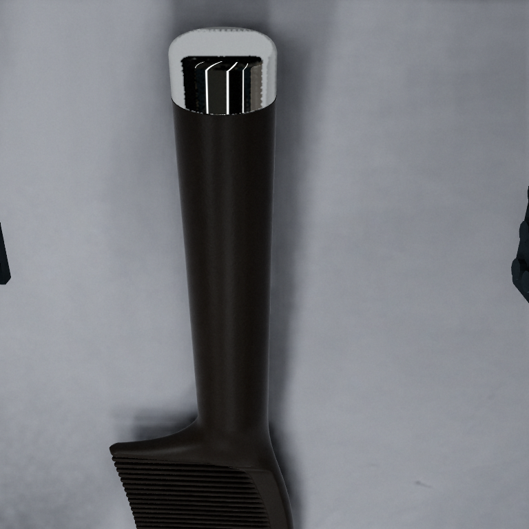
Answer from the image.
1. What's the sideways correction so the jaws line up with the dark brown comb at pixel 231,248? Measure in metres.
left 0.006 m
2. Wrist camera view: which way, up or down, to aim the gripper at the dark brown comb?
down
3. Along the gripper's axis, how far is the dark brown comb ahead of the jaws? Measure in metres.
about 0.009 m
4. sideways and vertical correction to aim the gripper at pixel 522,400? Measure in metres.
right 0.074 m, then down 0.076 m
